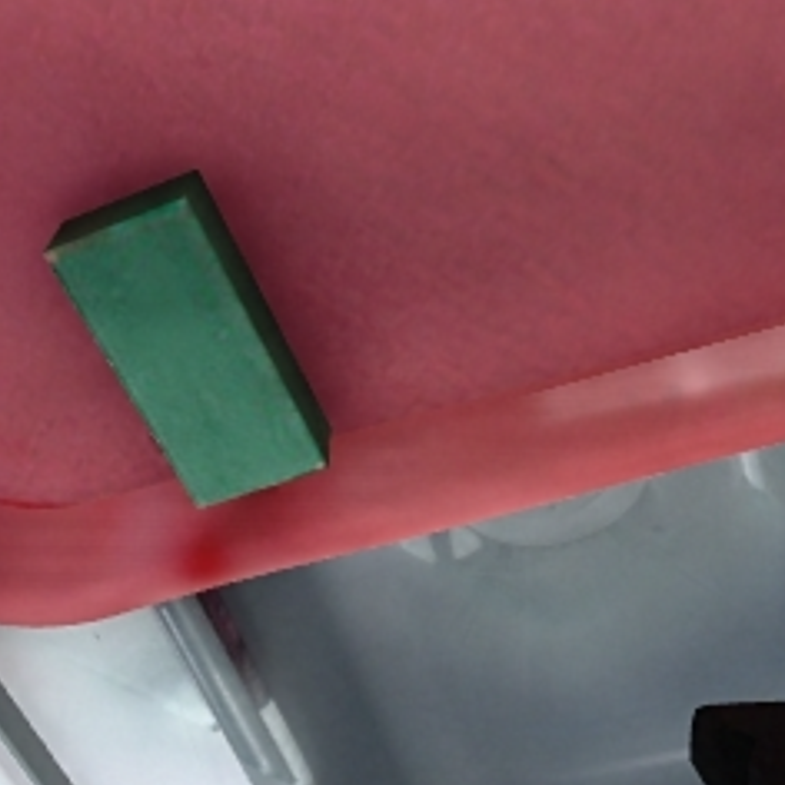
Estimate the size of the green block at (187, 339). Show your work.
Physical span: about 6.3 cm
Opposite edges: (115, 199), (264, 488)
Span in pixels = sqrt((264 - 115)^2 + (488 - 199)^2) = 325 px
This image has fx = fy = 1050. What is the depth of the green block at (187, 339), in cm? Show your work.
Depth = focal length * physical span / span in pixels = 1050 * 6.3 / 325 = 20.4 cm
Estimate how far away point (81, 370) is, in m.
0.212
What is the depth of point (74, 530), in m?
0.227
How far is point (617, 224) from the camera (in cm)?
19.1
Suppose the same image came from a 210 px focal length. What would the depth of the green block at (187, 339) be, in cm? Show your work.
Depth = focal length * physical span / span in pixels = 210 * 6.3 / 325 = 4.1 cm
